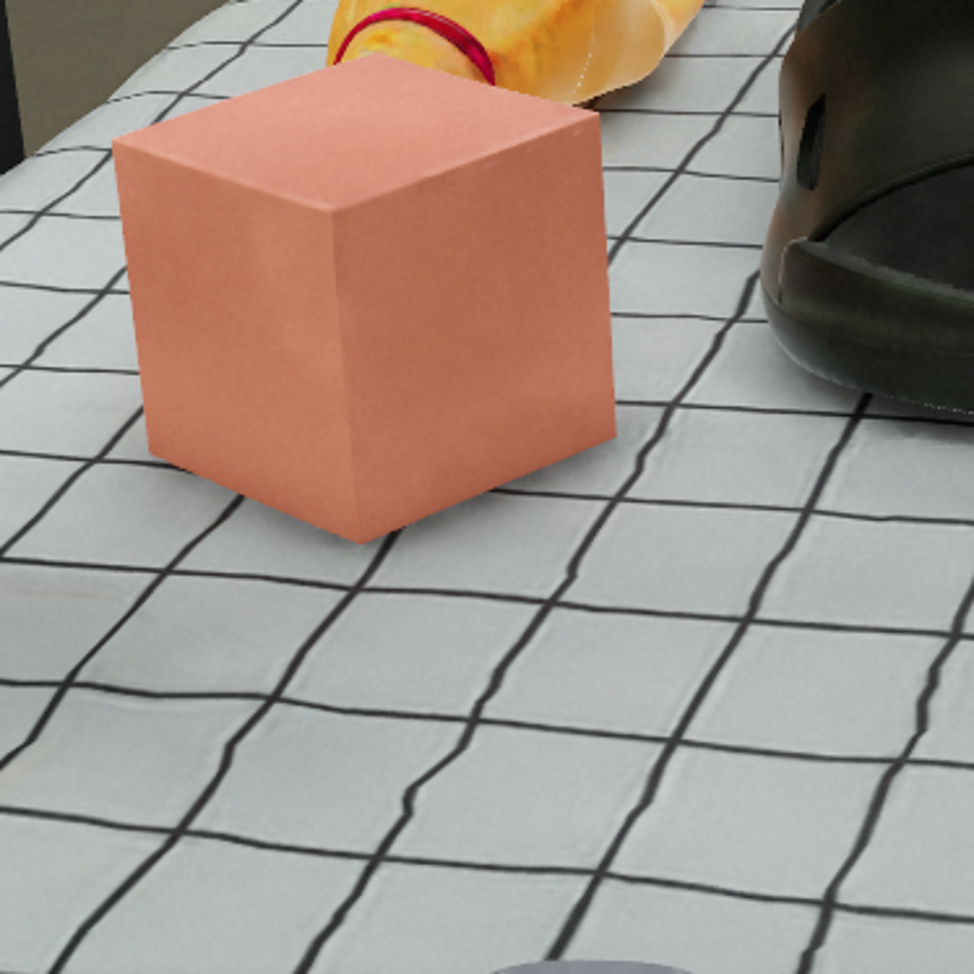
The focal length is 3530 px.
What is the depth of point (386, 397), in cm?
67.2
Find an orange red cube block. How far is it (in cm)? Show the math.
Pixel: (420, 313)
Edges: (133, 326), (608, 269)
Size in pixels = sqrt((608 - 133)^2 + (326 - 269)^2) = 478 px
Real size: about 9.6 cm
Distance from the camera = focal length * real size / size in pixels = 3530 * 9.6 / 478 = 70.9 cm
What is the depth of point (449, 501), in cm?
69.0
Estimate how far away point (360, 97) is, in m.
0.71
